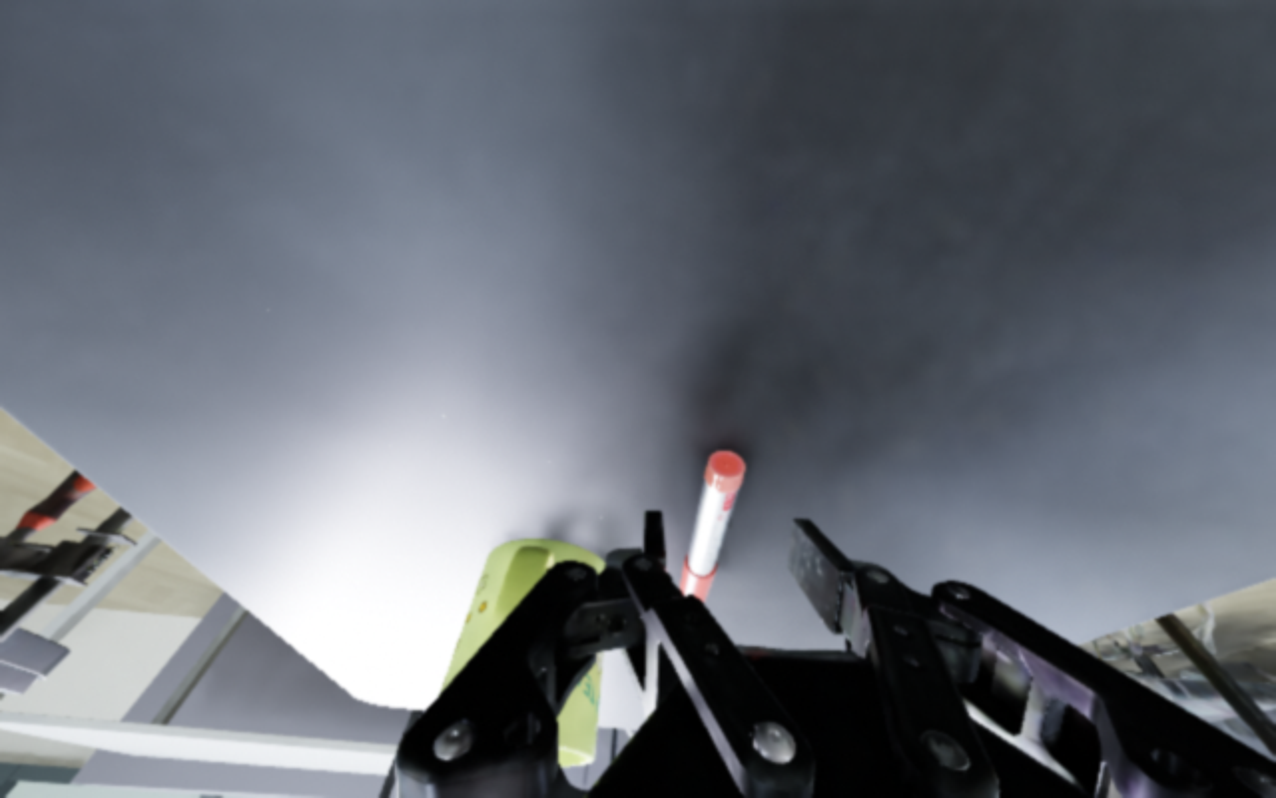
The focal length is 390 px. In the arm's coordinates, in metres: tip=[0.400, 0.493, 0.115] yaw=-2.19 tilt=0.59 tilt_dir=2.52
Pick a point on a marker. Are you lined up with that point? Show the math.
Marker: pixel (714, 493)
Going straight down, the gripper lands at: (718, 492)
Offset right in the picture ~ -0.001 m
Offset up in the picture ~ -0.002 m
Picture right, in the arm's axes = (cos(yaw), sin(yaw)) = (cos(-2.19), sin(-2.19)) = (-0.580, -0.814)
Picture up, in the arm's axes = (-sin(yaw), cos(yaw)) = (0.814, -0.580)
Move = offset right * picture right + offset up * picture up = -0.001 * (-0.580, -0.814) + (-0.002) * (0.814, -0.580) = (-0.001, 0.002) m
Goal = tip + move = (0.400, 0.493) + (-0.001, 0.002) = (0.399, 0.495) m
Distance to move = sqrt((-0.001)**2 + 0.002**2) = 0.002 m
Lined up (within 0.02 m)? 0.002 < 0.02, so yes
